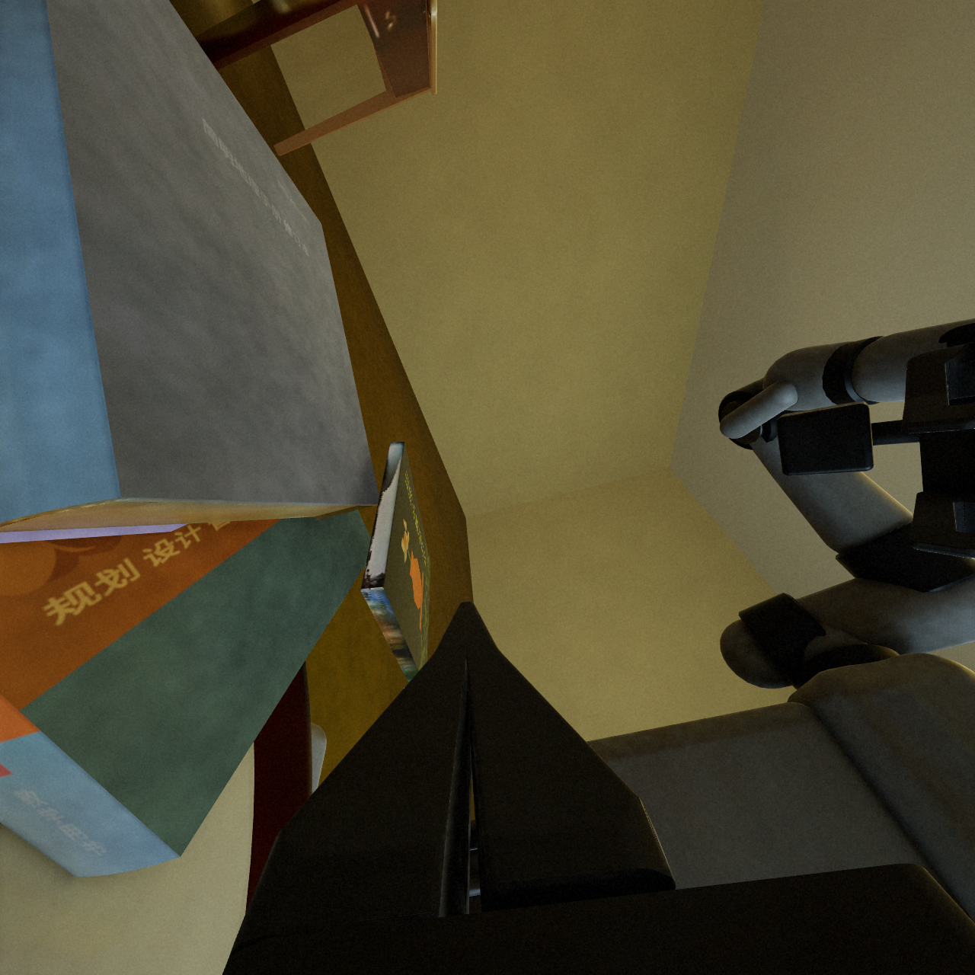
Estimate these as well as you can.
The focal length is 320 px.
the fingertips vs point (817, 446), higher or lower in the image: Lower
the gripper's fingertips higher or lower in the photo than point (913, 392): Lower
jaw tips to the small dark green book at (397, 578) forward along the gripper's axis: 41 mm
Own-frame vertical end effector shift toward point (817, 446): Up
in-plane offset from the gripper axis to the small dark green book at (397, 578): Left: 32 mm; down: 14 mm
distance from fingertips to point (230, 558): 103 mm
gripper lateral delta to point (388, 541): Left: 34 mm
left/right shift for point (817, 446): Right: 228 mm
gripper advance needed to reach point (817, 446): 101 mm
